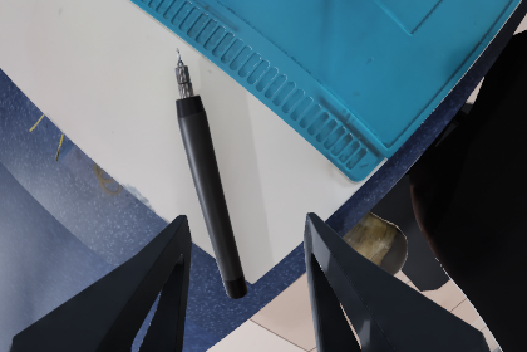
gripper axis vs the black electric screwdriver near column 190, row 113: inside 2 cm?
nope
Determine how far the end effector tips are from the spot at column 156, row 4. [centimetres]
My estimate: 14.4 cm.
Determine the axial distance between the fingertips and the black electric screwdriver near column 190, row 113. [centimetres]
Roughly 7.5 cm.
